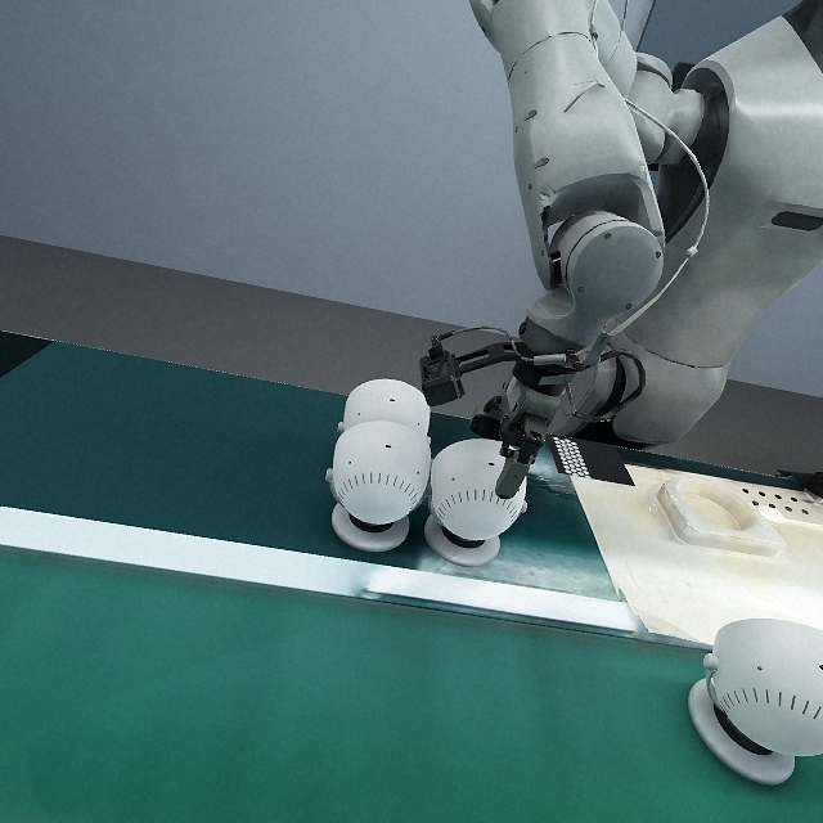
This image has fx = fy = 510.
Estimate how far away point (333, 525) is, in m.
0.615
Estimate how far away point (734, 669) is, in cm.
45.6
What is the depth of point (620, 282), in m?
0.425
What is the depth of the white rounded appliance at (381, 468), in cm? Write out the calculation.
True size ≈ 15.6 cm
Edge pixels: (355, 547), (397, 423)
Size in the image = √((397 - 355)² + (547 - 423)²) = 131 px
Distance = focal length × true size / size in the image = 510 × 15.6 / 131 = 60.7 cm
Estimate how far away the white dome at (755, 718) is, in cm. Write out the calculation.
True size ≈ 14.8 cm
Edge pixels: (755, 618), (755, 781)
Size in the image = 781 - 618 = 163 px
Distance = focal length × true size / size in the image = 510 × 14.8 / 163 = 46.3 cm
